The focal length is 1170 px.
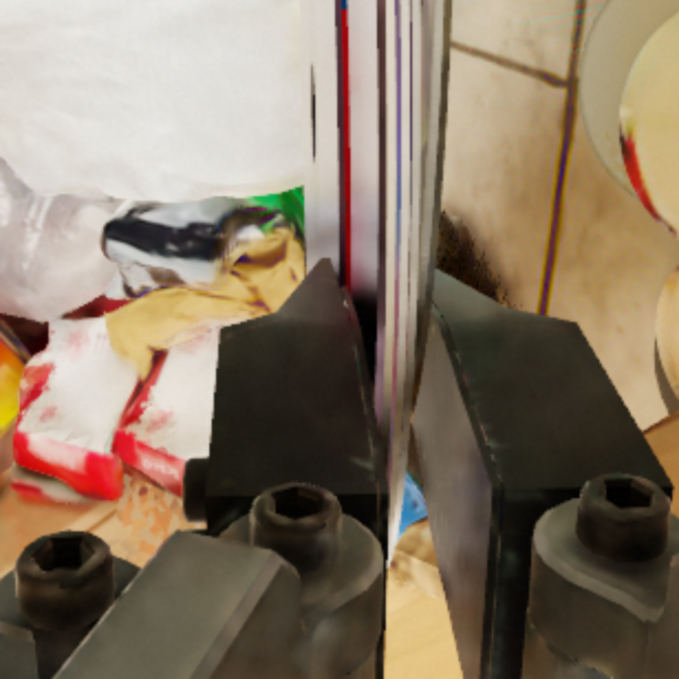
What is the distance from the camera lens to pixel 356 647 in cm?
6.8

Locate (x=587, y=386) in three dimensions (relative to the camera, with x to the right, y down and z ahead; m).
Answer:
(0.019, 0.003, 0.091)

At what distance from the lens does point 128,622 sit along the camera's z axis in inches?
2.04

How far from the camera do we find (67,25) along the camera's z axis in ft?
2.21

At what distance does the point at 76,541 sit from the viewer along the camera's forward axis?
6.4 centimetres

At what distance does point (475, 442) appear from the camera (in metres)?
0.08

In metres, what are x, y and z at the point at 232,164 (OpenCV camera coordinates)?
(-0.070, -0.115, 0.756)

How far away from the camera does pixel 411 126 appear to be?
0.09m

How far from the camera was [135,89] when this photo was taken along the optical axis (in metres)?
0.73

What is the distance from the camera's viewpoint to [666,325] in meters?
0.58

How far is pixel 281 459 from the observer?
80 mm

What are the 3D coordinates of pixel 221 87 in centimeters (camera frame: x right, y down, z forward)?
(-7.3, -15.5, 70.7)
